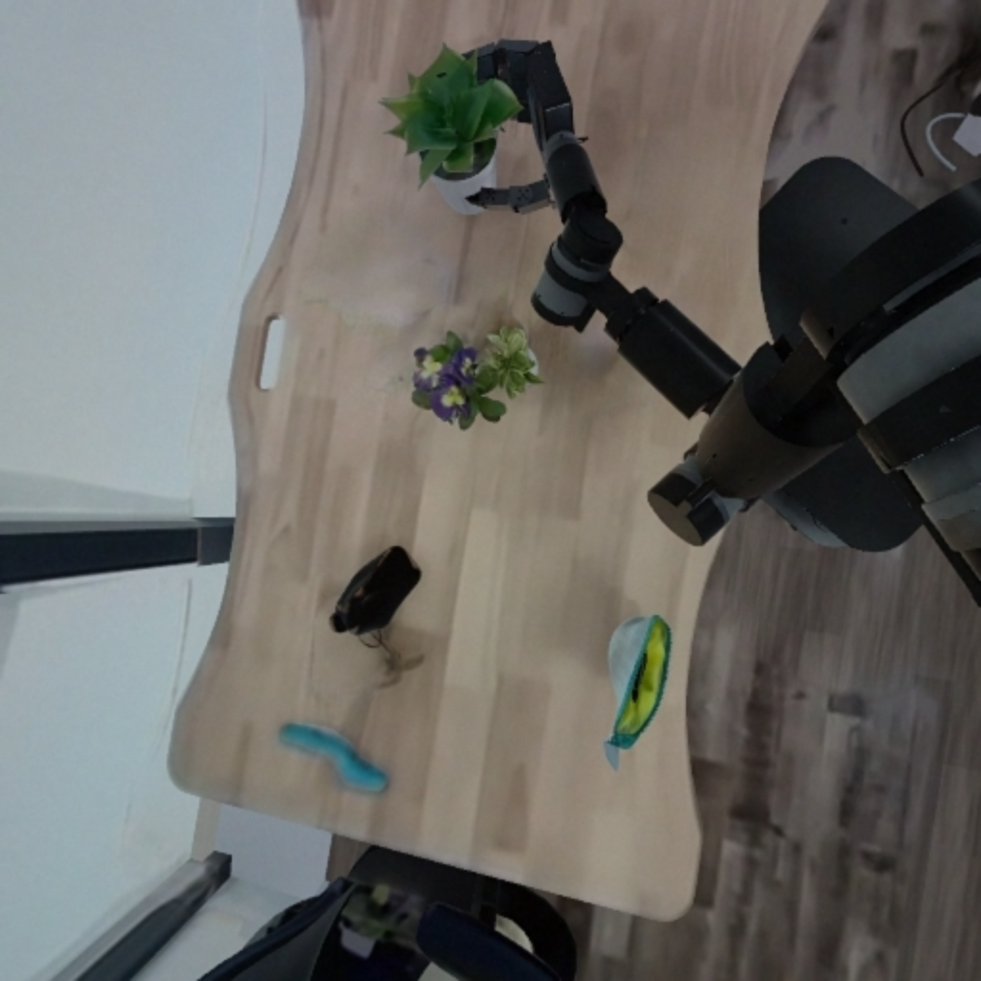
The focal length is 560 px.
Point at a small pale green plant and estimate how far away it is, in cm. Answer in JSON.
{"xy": [510, 351], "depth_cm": 76.5}
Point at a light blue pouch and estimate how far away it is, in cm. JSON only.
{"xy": [658, 644], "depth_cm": 63.2}
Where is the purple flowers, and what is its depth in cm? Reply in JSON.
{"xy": [456, 391], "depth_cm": 70.6}
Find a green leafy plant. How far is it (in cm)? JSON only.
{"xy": [456, 140], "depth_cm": 73.0}
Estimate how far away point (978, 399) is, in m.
0.20
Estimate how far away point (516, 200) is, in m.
0.74
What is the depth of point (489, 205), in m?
0.77
